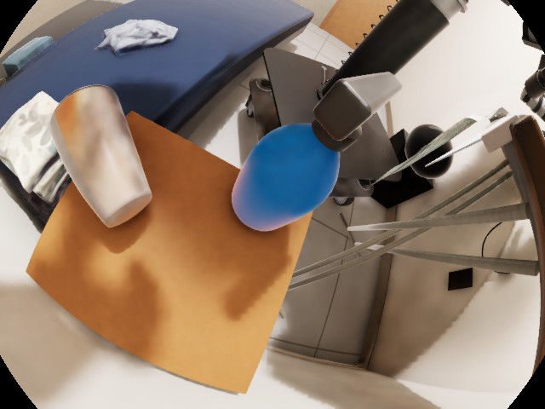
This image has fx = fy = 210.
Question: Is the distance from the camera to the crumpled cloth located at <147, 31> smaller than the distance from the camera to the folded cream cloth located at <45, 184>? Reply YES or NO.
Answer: NO.

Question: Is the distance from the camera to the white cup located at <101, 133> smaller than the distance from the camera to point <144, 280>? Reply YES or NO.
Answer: YES.

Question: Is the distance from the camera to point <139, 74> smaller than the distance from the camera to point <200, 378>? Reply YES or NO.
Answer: NO.

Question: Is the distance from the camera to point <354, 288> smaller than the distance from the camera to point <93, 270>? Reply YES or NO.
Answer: NO.

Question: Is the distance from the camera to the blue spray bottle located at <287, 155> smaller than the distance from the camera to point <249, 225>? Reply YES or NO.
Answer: YES.

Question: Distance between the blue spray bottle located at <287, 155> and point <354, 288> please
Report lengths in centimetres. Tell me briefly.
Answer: Around 103.5cm.

